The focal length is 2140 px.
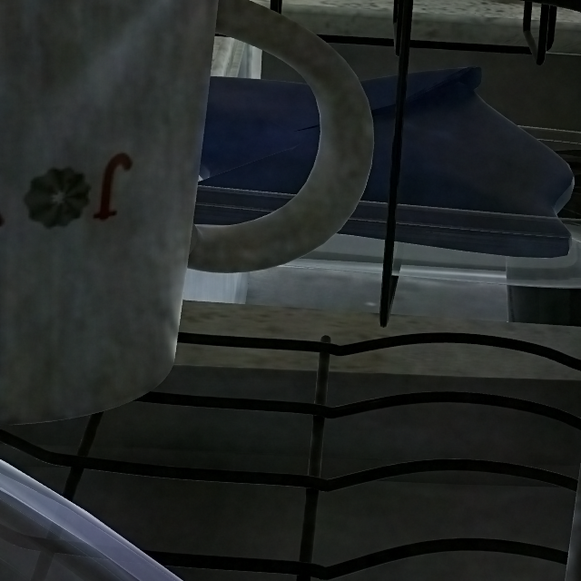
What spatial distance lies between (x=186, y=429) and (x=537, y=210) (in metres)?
0.11

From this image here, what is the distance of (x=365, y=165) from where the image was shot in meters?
0.48

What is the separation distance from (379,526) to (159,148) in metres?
0.10

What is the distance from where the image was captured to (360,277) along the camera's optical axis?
1227 millimetres

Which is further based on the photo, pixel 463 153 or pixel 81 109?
pixel 463 153

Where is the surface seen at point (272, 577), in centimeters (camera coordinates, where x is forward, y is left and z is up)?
(44.0, 0.4, -5.9)

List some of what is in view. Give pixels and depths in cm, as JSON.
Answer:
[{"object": "black dish rack", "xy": [83, 463], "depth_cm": 41.0}]

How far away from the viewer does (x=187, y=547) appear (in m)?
0.45

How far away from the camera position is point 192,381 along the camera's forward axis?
0.49 metres

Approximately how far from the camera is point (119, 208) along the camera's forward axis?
16.31 inches

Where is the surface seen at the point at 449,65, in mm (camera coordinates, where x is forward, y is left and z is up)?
(1204, -90, 126)

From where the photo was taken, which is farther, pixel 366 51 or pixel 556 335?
pixel 366 51

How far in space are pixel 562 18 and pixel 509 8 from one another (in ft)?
0.11

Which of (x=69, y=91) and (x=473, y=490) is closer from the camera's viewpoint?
(x=69, y=91)

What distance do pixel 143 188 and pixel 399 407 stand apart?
0.332 ft

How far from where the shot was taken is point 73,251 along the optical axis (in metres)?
0.41

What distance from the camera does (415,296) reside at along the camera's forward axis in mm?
1202

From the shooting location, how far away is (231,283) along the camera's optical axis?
109.1 cm
